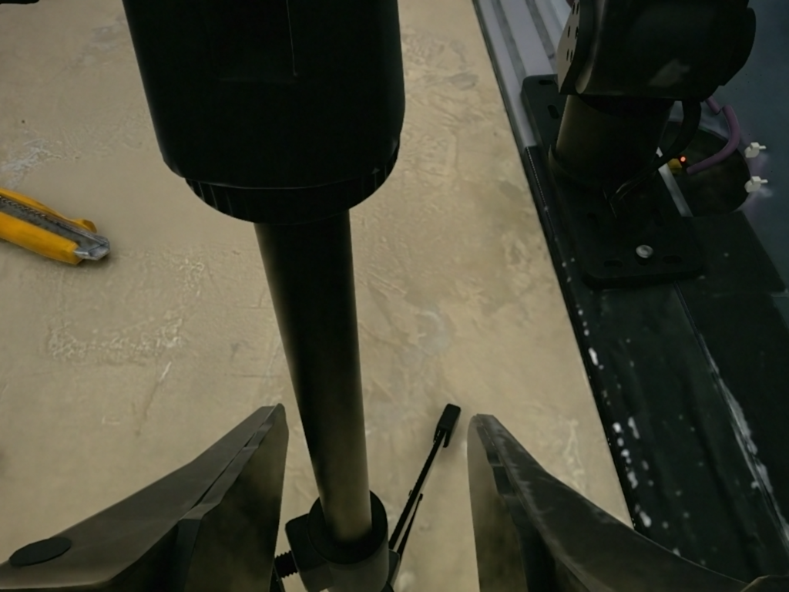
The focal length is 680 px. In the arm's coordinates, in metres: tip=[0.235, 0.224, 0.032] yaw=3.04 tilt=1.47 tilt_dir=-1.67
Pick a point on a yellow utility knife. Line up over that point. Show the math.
Yellow utility knife: pixel (20, 210)
Spot straight below the gripper: (382, 568)
Gap right in the picture ≈ -0.236 m
Gap up in the picture ≈ 0.230 m
Picture right, in the arm's axes = (cos(yaw), sin(yaw)) = (cos(3.04), sin(3.04)) = (-0.995, 0.101)
Picture up, in the arm's axes = (-sin(yaw), cos(yaw)) = (-0.101, -0.995)
Move = gap right × picture right + gap up × picture up = -0.236 × (-0.995, 0.101) + 0.230 × (-0.101, -0.995) = (0.212, -0.253) m
New position = tip + move = (0.235, 0.224) + (0.212, -0.253) = (0.447, -0.029) m
Length of the move = √(0.212² + (-0.253)²) = 0.330 m
Lined up before moving (within 0.02 m)? 0.330 ≥ 0.02, so no
